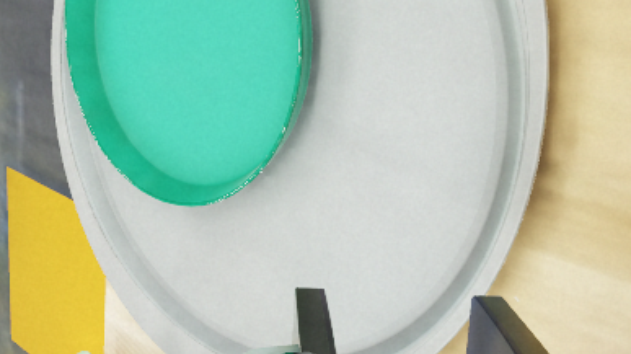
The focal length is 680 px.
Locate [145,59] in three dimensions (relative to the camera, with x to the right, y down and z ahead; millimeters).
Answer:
(-103, -71, 404)

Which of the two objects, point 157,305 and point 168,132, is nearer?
point 168,132

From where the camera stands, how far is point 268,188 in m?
0.369

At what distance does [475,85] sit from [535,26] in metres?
0.037

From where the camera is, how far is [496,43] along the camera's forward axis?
283 mm

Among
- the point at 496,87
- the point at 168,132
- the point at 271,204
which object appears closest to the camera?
the point at 496,87

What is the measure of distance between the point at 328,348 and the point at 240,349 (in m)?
0.284

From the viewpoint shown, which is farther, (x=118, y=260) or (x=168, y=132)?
(x=118, y=260)

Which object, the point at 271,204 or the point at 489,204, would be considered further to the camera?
the point at 271,204

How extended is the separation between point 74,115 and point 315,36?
0.206 meters

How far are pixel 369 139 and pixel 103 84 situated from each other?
0.649ft

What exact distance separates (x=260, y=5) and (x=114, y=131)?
0.457 ft

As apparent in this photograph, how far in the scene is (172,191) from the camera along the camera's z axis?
1.293 feet

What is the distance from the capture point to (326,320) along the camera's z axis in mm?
144

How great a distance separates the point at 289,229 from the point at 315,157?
0.147 feet

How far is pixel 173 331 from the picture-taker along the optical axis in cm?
42.7

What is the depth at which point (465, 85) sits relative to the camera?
0.294 metres

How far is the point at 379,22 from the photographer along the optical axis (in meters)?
0.312

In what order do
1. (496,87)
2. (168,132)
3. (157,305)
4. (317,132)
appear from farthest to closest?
(157,305)
(168,132)
(317,132)
(496,87)

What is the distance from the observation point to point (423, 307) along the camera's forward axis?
32.6 cm

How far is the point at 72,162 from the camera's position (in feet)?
1.495

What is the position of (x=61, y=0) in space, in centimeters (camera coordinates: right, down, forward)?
(-16.6, -11.5, 42.8)

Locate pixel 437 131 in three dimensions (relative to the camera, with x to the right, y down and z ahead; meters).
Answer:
(0.053, -0.020, 0.305)
